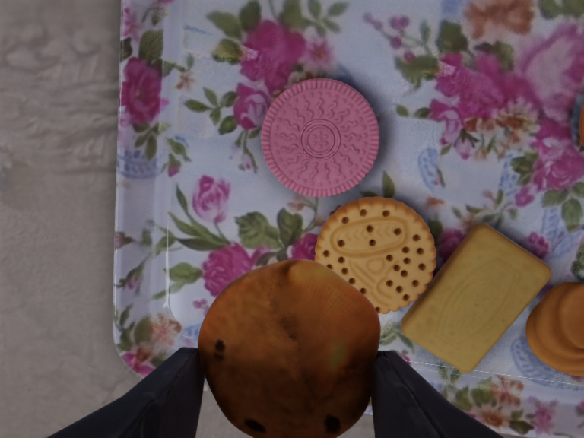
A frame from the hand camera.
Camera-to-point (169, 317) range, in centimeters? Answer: 26.5 cm.
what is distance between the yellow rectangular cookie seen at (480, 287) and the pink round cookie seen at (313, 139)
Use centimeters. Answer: 8.9 cm.
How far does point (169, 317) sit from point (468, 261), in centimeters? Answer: 13.0 cm.
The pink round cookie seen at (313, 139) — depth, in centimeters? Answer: 23.0 cm.
